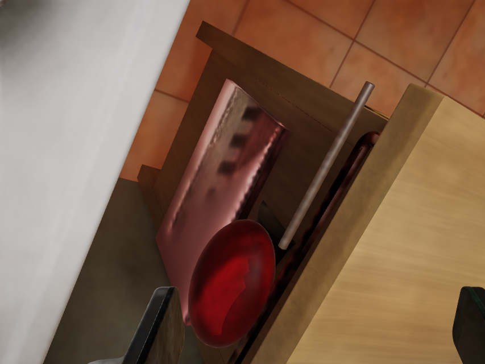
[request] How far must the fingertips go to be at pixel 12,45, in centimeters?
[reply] about 19.7 cm
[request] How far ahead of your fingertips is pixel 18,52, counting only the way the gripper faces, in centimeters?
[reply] about 11.1 cm
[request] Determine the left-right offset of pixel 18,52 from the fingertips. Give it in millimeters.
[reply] left by 149 mm
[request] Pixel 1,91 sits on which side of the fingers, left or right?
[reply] left
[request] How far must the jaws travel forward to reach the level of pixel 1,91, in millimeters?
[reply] about 107 mm
